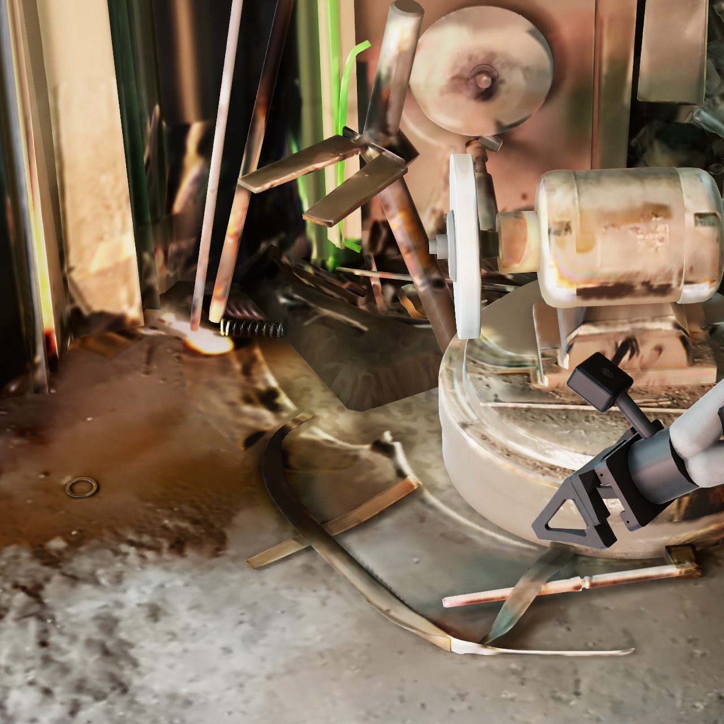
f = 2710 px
Input: Camera distance of the rectangular block located at (682, 555)? I need it in m.
Output: Approx. 2.96 m.
Input: From this vantage point, how far off is the wheel located at (455, 77)? I need it in m.
Output: Approx. 3.24 m.
Input: camera to pixel (577, 520) distance pls
I need it in m.
Output: Approx. 2.96 m.
